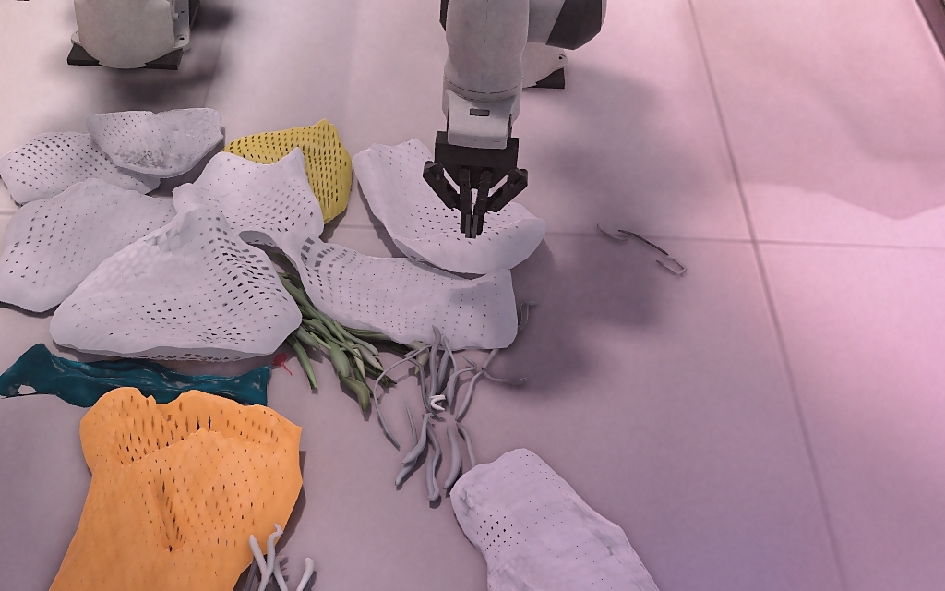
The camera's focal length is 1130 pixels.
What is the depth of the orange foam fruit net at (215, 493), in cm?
117.9
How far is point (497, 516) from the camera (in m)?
1.191
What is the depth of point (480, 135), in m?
1.196
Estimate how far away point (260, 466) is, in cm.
120.2
